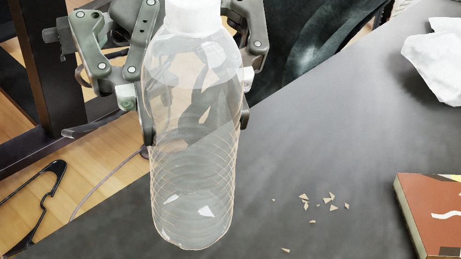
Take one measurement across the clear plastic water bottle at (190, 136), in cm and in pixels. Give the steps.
Real size ≈ 5.3 cm
Endpoints: (153, 136), (238, 137)
Apparent size = sqrt((238 - 153)^2 + (137 - 136)^2) = 85 px
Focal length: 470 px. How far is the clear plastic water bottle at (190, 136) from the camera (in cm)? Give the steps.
Depth = focal length * real size / apparent size = 470 * 5.3 / 85 = 29.3 cm
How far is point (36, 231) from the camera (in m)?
0.963
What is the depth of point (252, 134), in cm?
52.7
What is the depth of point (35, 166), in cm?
110.5
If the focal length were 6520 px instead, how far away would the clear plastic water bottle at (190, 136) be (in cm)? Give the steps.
Depth = focal length * real size / apparent size = 6520 * 5.3 / 85 = 406.5 cm
